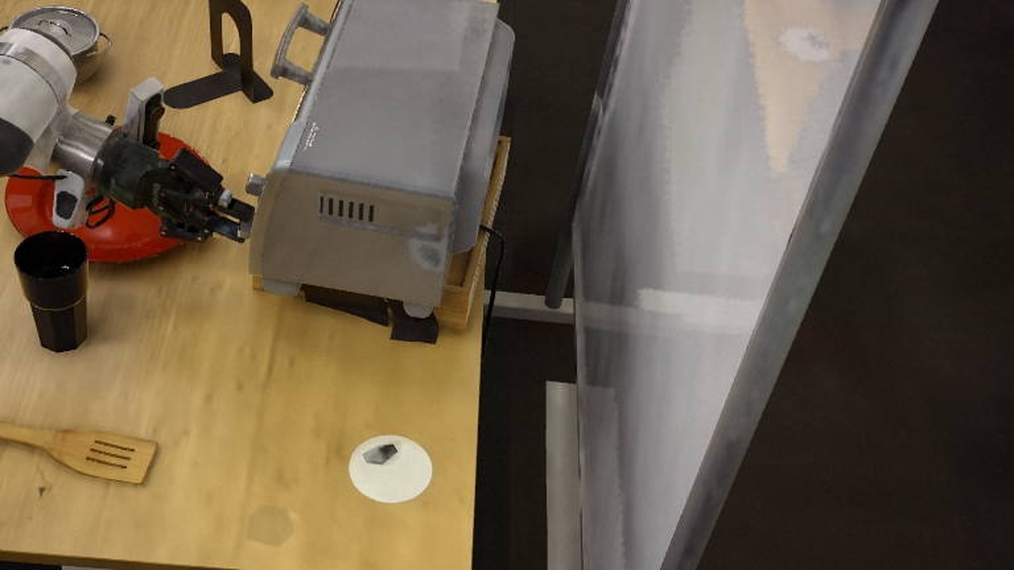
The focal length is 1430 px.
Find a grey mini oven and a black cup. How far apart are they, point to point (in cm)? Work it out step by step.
Grey mini oven: pixel (359, 132), depth ≈ 158.2 cm
Black cup: pixel (53, 302), depth ≈ 155.9 cm
Difference in the image plane ≈ 38.1 cm
Depth difference = 158.2 − 155.9 = 2.3 cm
Total distance = √(difference in the image plane² + depth difference²) = √(38.1² + 2.3²) = 38.2 cm
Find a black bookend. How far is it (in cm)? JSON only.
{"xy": [215, 89], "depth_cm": 199.7}
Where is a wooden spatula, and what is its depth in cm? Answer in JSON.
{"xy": [69, 442], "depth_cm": 153.1}
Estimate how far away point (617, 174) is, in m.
2.127
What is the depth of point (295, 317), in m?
1.711
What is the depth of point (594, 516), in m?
1.974
